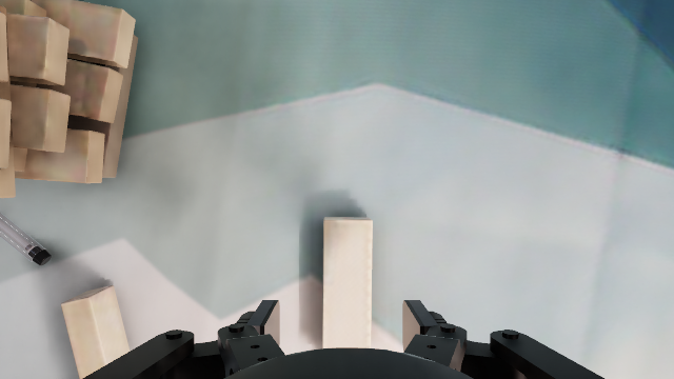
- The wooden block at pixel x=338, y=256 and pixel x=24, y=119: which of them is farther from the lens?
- The wooden block at pixel x=338, y=256
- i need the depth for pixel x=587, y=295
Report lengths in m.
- 0.247 meters
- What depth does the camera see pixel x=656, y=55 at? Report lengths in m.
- 0.244 meters
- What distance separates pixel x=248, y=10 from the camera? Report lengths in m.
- 0.240 meters
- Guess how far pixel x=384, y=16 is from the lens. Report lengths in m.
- 0.242 meters
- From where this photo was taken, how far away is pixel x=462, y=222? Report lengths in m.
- 0.245 meters
